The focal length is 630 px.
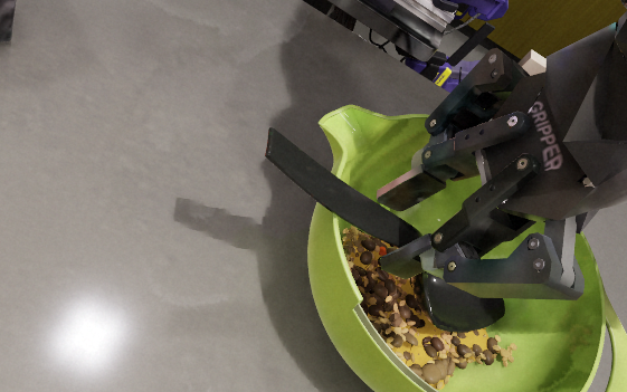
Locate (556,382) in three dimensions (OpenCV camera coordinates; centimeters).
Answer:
(14.1, 10.9, 36.9)

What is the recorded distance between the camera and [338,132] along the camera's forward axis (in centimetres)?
37.7

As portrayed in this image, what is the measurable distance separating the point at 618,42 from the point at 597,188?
5.9 centimetres

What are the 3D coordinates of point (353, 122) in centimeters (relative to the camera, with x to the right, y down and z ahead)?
(2.5, -4.5, 38.3)

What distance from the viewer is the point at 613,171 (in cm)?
25.2

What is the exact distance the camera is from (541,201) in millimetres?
278

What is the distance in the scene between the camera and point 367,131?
1.264 ft

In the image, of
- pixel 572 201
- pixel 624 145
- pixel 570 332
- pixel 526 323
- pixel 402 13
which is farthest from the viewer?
pixel 402 13

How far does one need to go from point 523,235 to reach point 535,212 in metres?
0.17

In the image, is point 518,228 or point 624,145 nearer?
point 624,145

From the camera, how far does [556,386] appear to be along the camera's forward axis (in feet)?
1.20

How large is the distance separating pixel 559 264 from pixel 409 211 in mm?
189

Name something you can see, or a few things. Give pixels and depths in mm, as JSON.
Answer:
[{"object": "black spoon", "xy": [332, 191], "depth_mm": 320}, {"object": "lime green bowl", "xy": [561, 344], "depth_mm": 391}]

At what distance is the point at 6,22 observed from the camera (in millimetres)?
380

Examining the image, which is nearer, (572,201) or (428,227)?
(572,201)

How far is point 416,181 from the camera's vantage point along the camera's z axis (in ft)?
1.16

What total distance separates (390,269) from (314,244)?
44 mm

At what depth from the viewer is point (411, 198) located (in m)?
0.37
